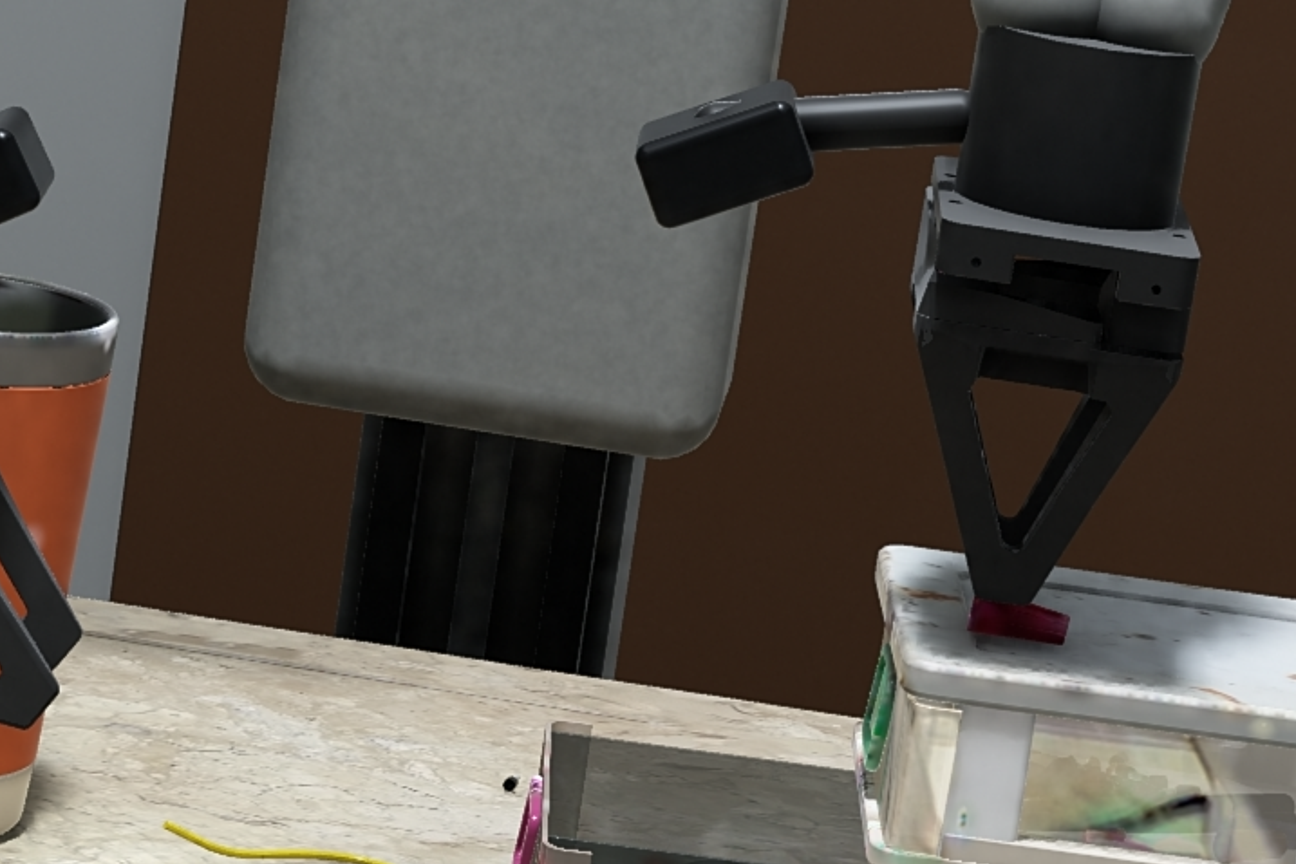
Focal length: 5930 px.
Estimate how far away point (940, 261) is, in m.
1.462
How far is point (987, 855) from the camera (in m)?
1.504
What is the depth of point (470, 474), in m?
2.202
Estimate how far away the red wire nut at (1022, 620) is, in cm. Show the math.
Physical size ≈ 2.6 cm
Endpoints: (970, 613), (1067, 627)
Size in pixels = sqrt((1067 - 970)^2 + (627 - 613)^2) = 98 px
Depth = focal length * physical size / size in pixels = 5930 * 2.6 / 98 = 157.3 cm
